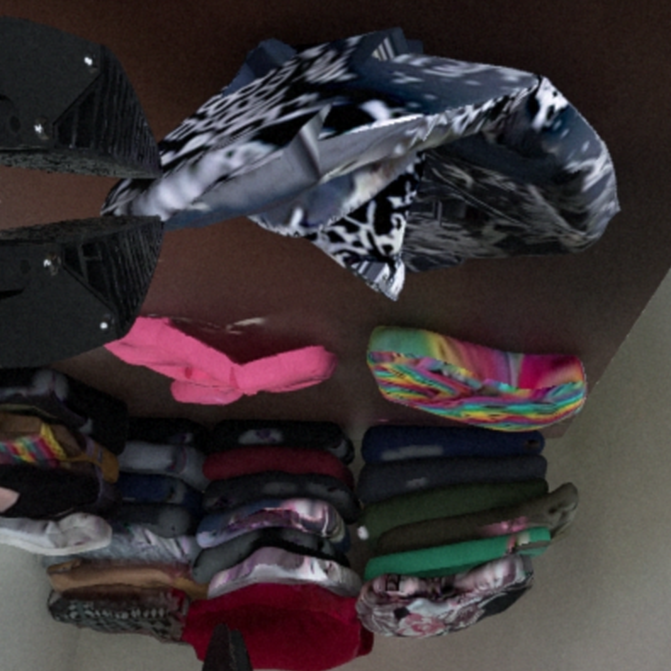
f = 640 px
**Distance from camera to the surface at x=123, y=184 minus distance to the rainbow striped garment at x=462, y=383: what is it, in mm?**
-385 mm

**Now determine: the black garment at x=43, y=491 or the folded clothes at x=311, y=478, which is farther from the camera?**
the folded clothes

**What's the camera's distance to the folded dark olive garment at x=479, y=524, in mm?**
962 mm

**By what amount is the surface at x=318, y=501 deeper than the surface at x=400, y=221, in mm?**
717 mm

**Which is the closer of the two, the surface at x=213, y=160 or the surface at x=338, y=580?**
the surface at x=213, y=160

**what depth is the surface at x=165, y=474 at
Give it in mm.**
1082 mm

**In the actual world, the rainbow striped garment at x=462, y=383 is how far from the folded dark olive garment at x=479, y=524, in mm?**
426 mm

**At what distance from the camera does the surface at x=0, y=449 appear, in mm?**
849 mm

